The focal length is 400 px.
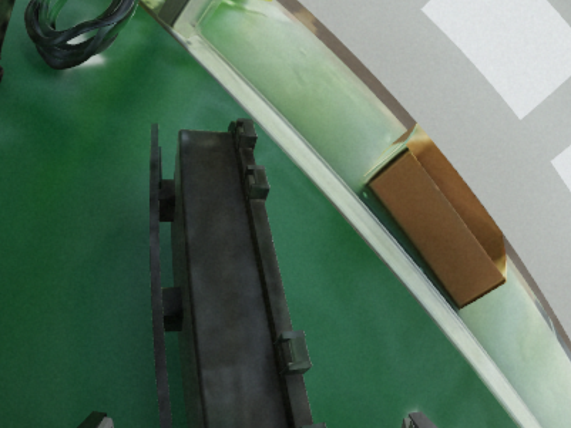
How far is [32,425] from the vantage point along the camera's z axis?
134mm

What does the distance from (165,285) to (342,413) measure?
0.152 meters

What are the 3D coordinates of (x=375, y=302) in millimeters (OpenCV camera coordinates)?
(85, 82, 363)

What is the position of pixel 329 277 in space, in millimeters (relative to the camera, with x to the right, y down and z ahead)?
(38, 55, 339)

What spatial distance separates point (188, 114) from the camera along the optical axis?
1.136ft

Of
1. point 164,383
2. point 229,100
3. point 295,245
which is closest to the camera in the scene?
point 164,383

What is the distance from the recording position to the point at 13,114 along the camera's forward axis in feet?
0.717

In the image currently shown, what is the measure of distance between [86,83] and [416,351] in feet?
1.256

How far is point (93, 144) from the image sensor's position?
253 millimetres

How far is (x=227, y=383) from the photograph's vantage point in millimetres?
119

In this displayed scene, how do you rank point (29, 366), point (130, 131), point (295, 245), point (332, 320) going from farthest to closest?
point (295, 245) → point (332, 320) → point (130, 131) → point (29, 366)

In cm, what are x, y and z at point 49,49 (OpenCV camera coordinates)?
(-17.9, -12.7, 25.0)

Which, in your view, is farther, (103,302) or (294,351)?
(103,302)

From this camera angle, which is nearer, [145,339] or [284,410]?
[284,410]

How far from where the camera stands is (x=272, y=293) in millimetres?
138

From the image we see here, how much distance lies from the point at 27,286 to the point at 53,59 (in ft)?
0.615

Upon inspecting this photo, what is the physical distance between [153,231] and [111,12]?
0.601 feet

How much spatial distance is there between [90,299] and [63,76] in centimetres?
18.8

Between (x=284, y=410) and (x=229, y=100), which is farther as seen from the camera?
(x=229, y=100)

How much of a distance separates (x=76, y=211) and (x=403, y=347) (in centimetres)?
30.0

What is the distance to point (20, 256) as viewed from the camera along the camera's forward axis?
0.578 feet

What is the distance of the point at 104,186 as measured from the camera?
24.0cm

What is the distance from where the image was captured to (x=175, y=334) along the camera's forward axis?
21.4 centimetres
